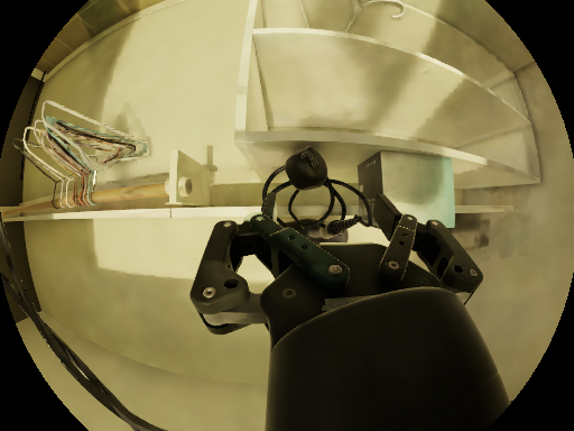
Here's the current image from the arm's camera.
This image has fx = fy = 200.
<question>How far into the scene is the clothes hanger at <91, 164>, counting from the camera?</question>
<answer>14.1 in.</answer>
<question>Estimate the camera's range to the surface at <216, 121>.</question>
<answer>24.1 in.</answer>
<question>If I'm looking through this camera, how far away is the surface at <444, 86>?</question>
<answer>10.8 in.</answer>
<question>Between the clothes hanger at <91, 164> and the surface at <338, 415>, what's the distance?</question>
<answer>26.4 in.</answer>
